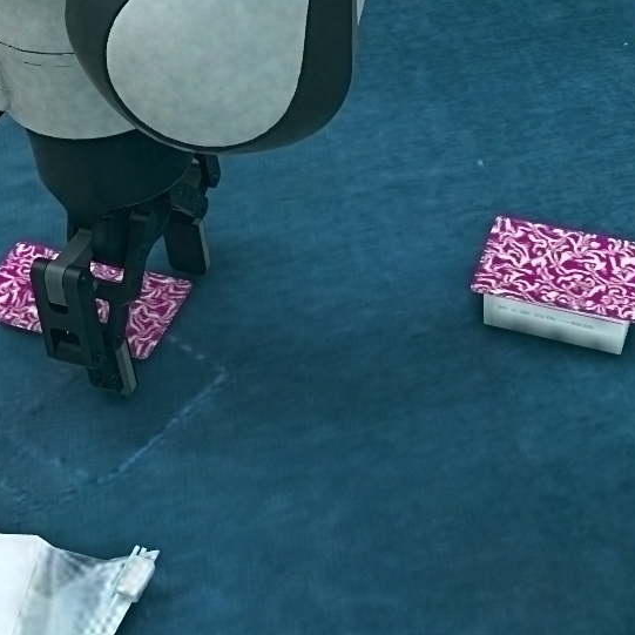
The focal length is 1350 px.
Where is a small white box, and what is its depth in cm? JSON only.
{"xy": [497, 312], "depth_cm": 70.2}
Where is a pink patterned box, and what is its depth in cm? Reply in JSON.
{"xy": [527, 245], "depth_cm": 71.9}
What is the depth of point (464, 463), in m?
0.645
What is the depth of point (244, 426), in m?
0.666
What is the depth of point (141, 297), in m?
0.732
